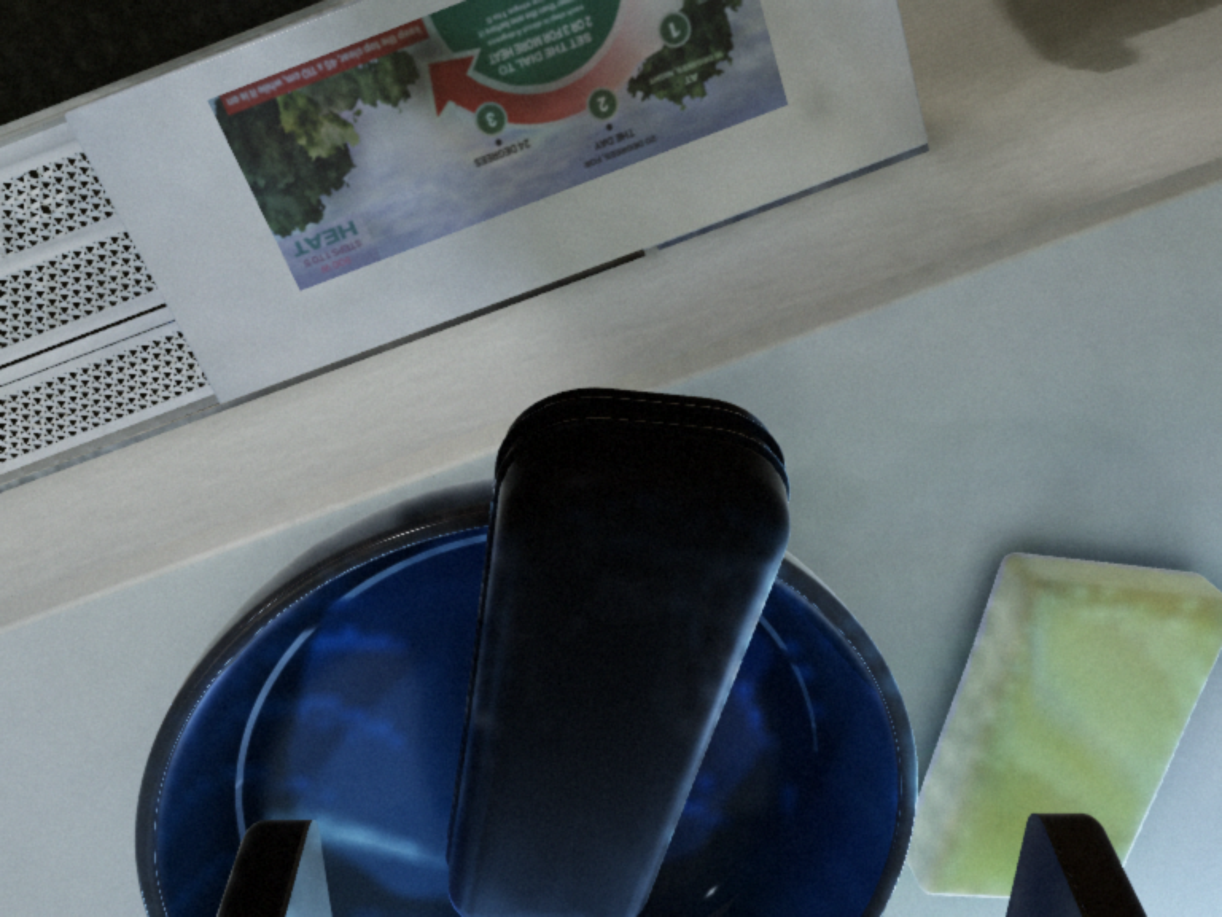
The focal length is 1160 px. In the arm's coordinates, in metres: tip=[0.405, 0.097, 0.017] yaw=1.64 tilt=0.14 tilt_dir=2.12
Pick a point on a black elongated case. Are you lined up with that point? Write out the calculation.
Black elongated case: pixel (581, 792)
Going straight down, the gripper lands at: (598, 527)
Error right in the picture ≈ -0.002 m
Error up in the picture ≈ -0.081 m
Picture right, in the arm's axes = (cos(yaw), sin(yaw)) = (cos(1.64), sin(1.64)) = (-0.069, 0.998)
Picture up, in the arm's axes = (-sin(yaw), cos(yaw)) = (-0.998, -0.069)
Move = error right × picture right + error up × picture up = -0.002 × (-0.069, 0.998) + (-0.081) × (-0.998, -0.069) = (0.081, 0.004) m
Goal = tip + move = (0.405, 0.097) + (0.081, 0.004) = (0.486, 0.101) m
Length of the move = √(0.081² + 0.004²) = 0.081 m
Lined up (within 0.02 m)? 0.081 ≥ 0.02, so no
